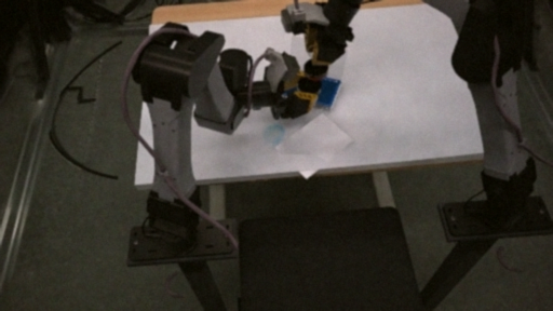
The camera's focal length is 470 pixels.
**Tell me how far into the scene the white paper sheet @ 320,133 sits, measured from the camera. No need to be exact.**
Approximately 106 cm.

**what is distance of the spot at 372,36 to the camera
No need to be exact.**
Approximately 123 cm.

**Ranking the spot at 266,56 and the spot at 313,123 by distance from the camera, which comes out farther?**
The spot at 313,123.

